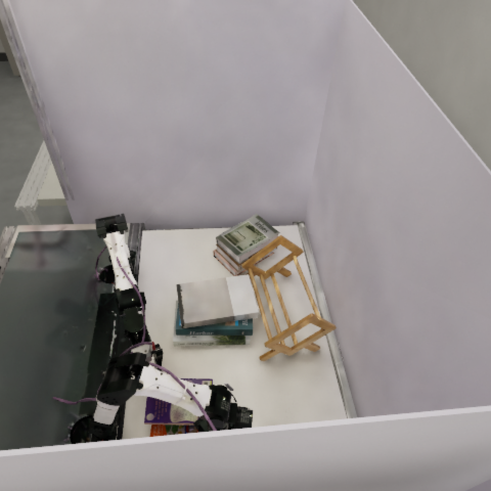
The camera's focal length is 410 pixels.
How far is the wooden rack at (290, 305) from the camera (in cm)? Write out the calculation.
Real size ≈ 40.4 cm
Edge pixels: (277, 237), (299, 350)
Size in the image = sqrt((299 - 277)^2 + (350 - 237)^2) = 115 px
Distance from the camera = focal length * real size / size in the image = 410 * 40.4 / 115 = 144.0 cm
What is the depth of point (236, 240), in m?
1.642
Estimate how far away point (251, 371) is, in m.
1.388
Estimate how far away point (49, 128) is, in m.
1.475
